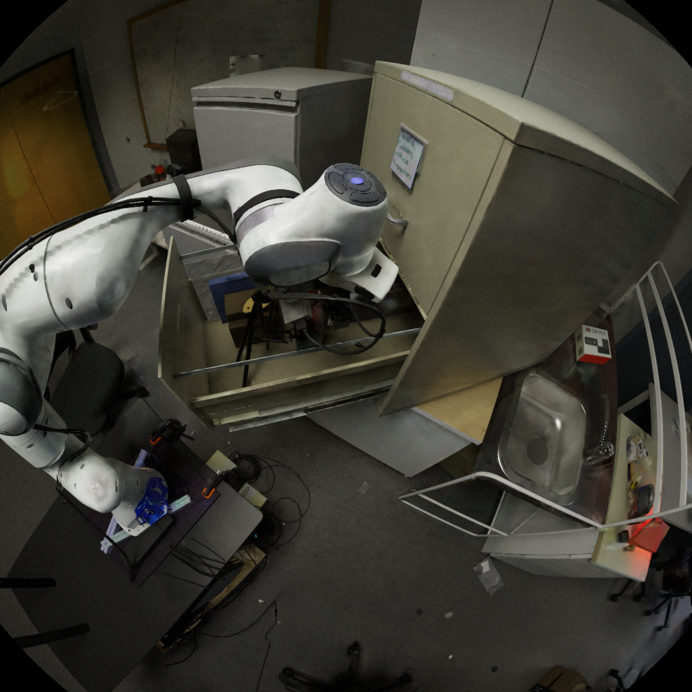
<question>Of the two, the surface at (x=516, y=344) and the surface at (x=576, y=259), which one is farther back? Answer in a sentence.</question>
<answer>Of the surface at (x=516, y=344) and the surface at (x=576, y=259), the more remote from the camera is the surface at (x=516, y=344).</answer>
<question>Depth estimate for the small black tripod located at (x=258, y=299), please. Answer in a sentence.</question>
<answer>The photo places the small black tripod located at (x=258, y=299) at a depth of 57 centimeters.</answer>
<question>quick check: the surface at (x=477, y=576) or the surface at (x=565, y=306) closer to cam? Answer in a sentence.</question>
<answer>In the comparison between the surface at (x=477, y=576) and the surface at (x=565, y=306), the closer to the camera is the surface at (x=565, y=306).</answer>
<question>What is the distance between the camera and the surface at (x=517, y=59)? Answer in a sentence.</question>
<answer>The surface at (x=517, y=59) appears at a camera distance of 51 centimeters.</answer>
<question>What depth would a depth sensor at the camera report for the surface at (x=512, y=356)? Answer in a sentence.</question>
<answer>The estimated depth of the surface at (x=512, y=356) from the camera is 79 centimeters.</answer>
<question>So how far is the surface at (x=322, y=311) from the small black tripod located at (x=258, y=299)? Answer in a sentence.</question>
<answer>Measured in 3D, the distance from the surface at (x=322, y=311) to the small black tripod located at (x=258, y=299) is 17 centimeters.</answer>
